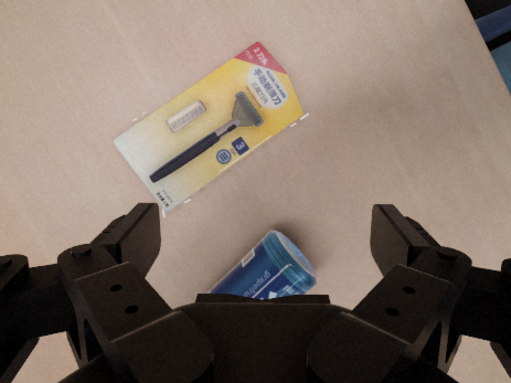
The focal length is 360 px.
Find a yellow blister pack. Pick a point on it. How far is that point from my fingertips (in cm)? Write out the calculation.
Where the fingertips would meet: at (265, 220), depth ≈ 15.1 cm
Yellow blister pack: at (252, 93), depth ≈ 37.5 cm
Ahead = object depth - fingertip depth = 37.5 - 15.1 = 22.4 cm
Right of the fingertips ≈ -1.4 cm
Down from the fingertips ≈ -8.4 cm
Total distance = sqrt(ahead^2 + right^2 + down^2) = sqrt(22.4^2 + (-1.4)^2 + (-8.4)^2) = 24.0 cm
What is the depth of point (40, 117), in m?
0.36
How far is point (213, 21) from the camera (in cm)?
37.0
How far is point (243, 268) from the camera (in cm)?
34.4
